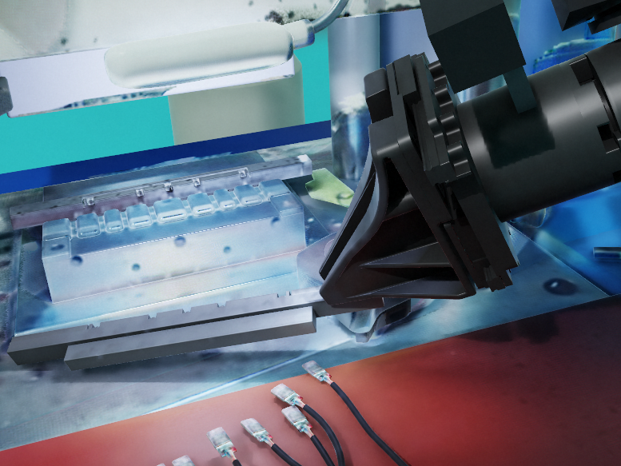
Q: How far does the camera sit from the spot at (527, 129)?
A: 290 mm.
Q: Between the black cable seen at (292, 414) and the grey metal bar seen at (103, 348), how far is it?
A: 117 mm.
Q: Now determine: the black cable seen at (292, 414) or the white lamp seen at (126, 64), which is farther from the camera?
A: The black cable.
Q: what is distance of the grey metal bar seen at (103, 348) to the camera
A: 400 mm.
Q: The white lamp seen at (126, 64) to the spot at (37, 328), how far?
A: 205 mm.
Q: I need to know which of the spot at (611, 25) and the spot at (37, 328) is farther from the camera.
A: The spot at (37, 328).
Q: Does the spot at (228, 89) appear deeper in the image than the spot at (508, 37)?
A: Yes.
